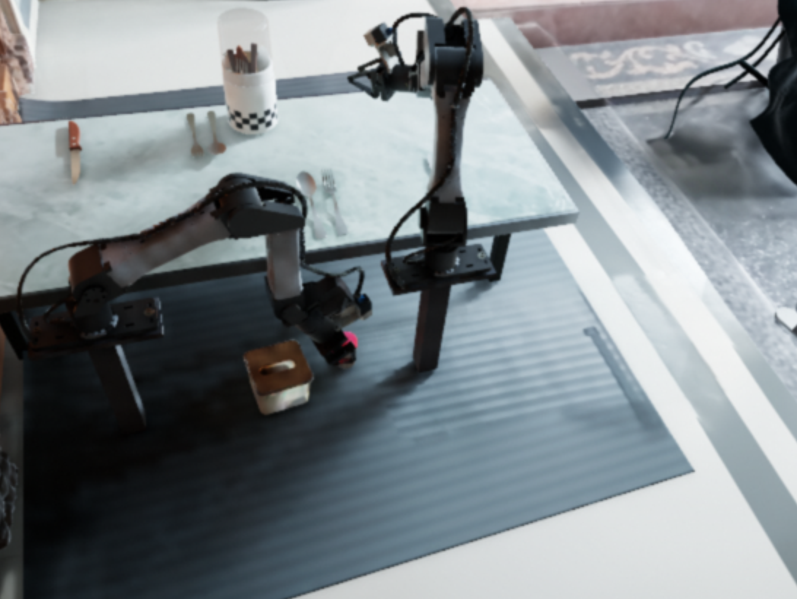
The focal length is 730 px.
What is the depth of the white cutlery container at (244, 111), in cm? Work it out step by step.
Actual span ≈ 10.9 cm
Opposite edges: (226, 107), (277, 105)
Apparent span = sqrt((277 - 226)^2 + (107 - 105)^2) = 51 px
Depth = focal length * actual span / apparent span = 730 * 10.9 / 51 = 156.0 cm
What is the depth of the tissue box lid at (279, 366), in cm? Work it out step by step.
Actual span ≈ 11.9 cm
Opposite edges: (249, 375), (306, 359)
Apparent span = sqrt((306 - 249)^2 + (375 - 359)^2) = 59 px
Depth = focal length * actual span / apparent span = 730 * 11.9 / 59 = 147.2 cm
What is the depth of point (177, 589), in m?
1.288
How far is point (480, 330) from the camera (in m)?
1.739
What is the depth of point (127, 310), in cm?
126.3
